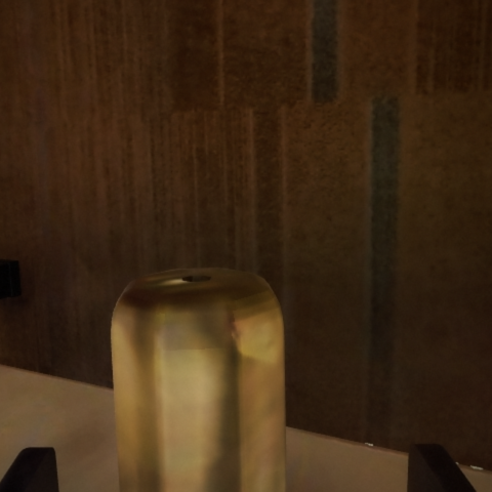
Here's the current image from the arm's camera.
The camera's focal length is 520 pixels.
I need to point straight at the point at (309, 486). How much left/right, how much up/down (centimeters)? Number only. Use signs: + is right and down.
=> [+4.8, +12.5]
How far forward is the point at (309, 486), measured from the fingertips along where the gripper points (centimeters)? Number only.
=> 17.2
